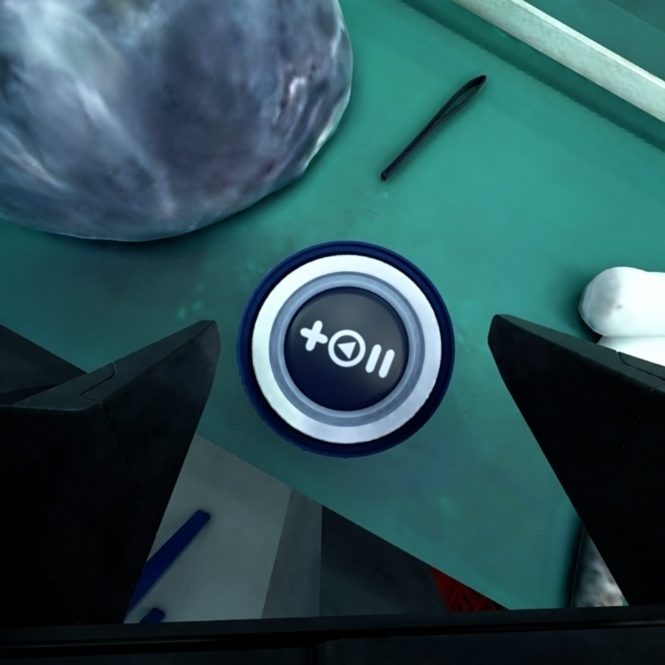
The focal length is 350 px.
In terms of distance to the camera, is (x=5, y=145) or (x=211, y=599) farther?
(x=211, y=599)

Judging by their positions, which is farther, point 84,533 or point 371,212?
point 371,212

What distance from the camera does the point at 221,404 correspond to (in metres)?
0.229

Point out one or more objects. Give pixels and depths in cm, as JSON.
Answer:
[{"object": "dark blue cylinder", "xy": [383, 343], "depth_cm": 13.4}]

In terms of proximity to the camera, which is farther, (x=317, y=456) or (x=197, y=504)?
(x=197, y=504)

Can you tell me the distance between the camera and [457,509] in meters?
0.230

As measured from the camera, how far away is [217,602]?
2.678 ft

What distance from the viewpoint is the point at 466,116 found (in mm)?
234

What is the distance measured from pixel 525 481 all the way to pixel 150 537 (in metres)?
0.233

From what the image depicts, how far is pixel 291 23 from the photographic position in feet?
0.531

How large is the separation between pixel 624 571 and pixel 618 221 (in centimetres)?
24.3

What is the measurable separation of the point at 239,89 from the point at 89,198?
0.280 feet

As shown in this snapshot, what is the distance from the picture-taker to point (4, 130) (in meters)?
0.131

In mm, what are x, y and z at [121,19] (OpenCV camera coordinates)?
(-73, -108, 121)

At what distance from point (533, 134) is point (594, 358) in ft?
0.737

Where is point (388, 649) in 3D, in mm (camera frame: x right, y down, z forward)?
(5, 26, 29)

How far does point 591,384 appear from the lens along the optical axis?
0.244 feet

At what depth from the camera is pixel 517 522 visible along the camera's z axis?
0.231 meters
